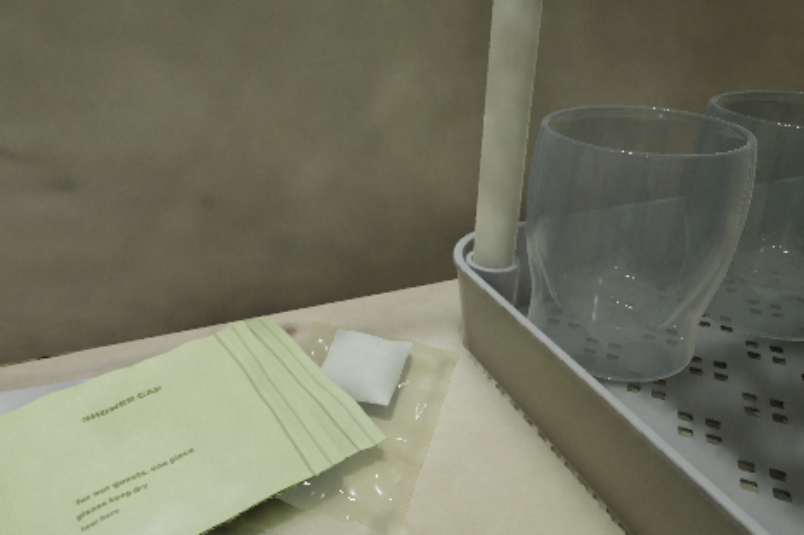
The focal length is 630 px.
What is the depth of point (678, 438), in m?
0.195
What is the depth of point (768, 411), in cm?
20.6
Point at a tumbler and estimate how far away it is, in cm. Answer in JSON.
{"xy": [602, 251], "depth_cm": 19.8}
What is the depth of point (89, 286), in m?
0.236
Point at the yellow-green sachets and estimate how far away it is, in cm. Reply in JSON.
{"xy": [198, 461], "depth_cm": 17.0}
